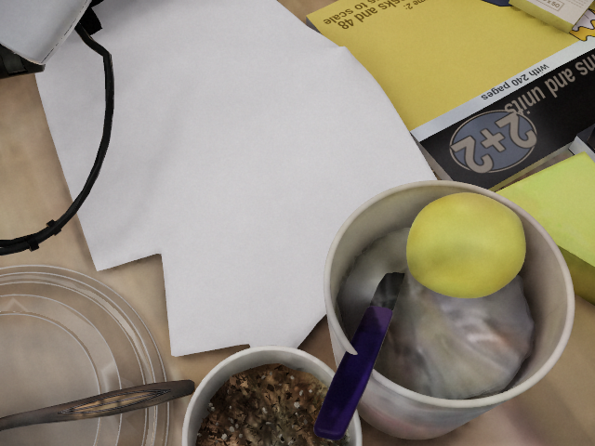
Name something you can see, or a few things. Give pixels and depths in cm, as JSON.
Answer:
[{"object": "purple knife", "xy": [352, 373], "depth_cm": 22.8}, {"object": "lemon", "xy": [458, 233], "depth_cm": 24.8}]

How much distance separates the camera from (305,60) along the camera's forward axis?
1.322 ft

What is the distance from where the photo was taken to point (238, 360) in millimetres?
304

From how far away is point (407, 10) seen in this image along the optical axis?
1.549 ft

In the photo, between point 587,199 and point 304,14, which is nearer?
point 587,199

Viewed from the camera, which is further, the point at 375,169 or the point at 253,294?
the point at 375,169

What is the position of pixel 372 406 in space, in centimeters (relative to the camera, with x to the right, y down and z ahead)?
(3.4, 8.2, 28.2)

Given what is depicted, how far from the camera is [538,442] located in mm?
332

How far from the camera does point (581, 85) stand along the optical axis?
434 mm

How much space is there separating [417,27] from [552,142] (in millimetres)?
131

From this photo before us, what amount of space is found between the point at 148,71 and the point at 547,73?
27.4cm

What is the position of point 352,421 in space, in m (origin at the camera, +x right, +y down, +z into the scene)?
(0.025, 0.091, 0.289)

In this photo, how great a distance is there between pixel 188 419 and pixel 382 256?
0.12 m

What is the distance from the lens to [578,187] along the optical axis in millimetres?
365

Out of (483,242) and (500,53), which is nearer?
(483,242)

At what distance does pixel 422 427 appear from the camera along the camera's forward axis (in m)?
0.28

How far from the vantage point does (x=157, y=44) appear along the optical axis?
1.411ft

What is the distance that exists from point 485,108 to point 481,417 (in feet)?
0.67
